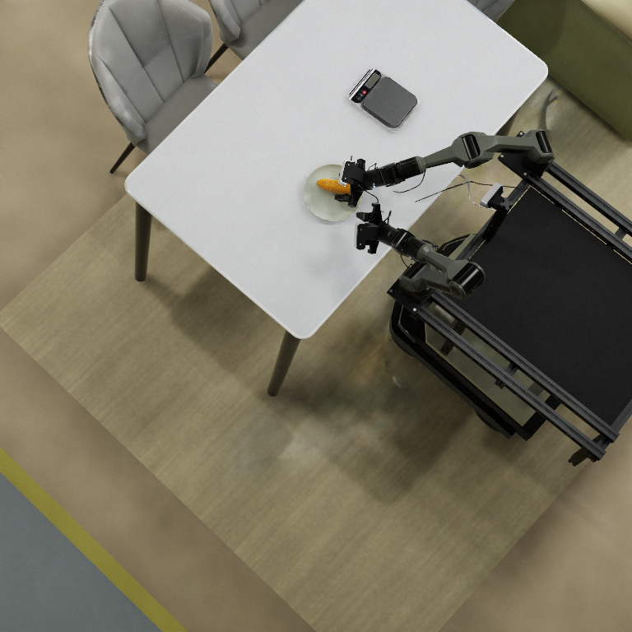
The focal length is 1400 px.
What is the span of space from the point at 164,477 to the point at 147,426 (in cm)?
19.3

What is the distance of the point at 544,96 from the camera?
5407 mm

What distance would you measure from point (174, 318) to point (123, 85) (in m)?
0.92

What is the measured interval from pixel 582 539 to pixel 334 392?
101.8cm

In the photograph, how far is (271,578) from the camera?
4.82 meters

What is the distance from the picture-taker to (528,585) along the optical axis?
487.5 centimetres

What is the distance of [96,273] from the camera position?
5079mm

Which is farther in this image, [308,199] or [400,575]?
[400,575]

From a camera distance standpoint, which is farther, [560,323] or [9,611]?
[9,611]

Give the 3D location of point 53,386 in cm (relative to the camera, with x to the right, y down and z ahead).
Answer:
(-93.2, 24.9, 495.2)

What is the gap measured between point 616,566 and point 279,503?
1.21m

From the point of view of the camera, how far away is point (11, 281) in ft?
16.56

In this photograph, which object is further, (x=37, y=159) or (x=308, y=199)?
(x=37, y=159)

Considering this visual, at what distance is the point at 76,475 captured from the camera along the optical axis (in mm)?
4870

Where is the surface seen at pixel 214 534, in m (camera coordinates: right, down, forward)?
(-0.353, 0.758, 4.847)

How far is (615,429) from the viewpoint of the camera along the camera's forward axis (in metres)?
4.32

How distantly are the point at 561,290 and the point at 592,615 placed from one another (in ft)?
4.01

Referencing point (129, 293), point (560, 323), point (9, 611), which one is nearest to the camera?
point (560, 323)

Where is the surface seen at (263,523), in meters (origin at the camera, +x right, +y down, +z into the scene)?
(-0.182, 0.724, 4.869)

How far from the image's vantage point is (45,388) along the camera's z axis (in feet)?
16.23

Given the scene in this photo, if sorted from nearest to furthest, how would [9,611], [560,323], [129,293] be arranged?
[560,323] < [9,611] < [129,293]

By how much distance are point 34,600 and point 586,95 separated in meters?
2.73

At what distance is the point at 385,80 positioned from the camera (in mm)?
4513
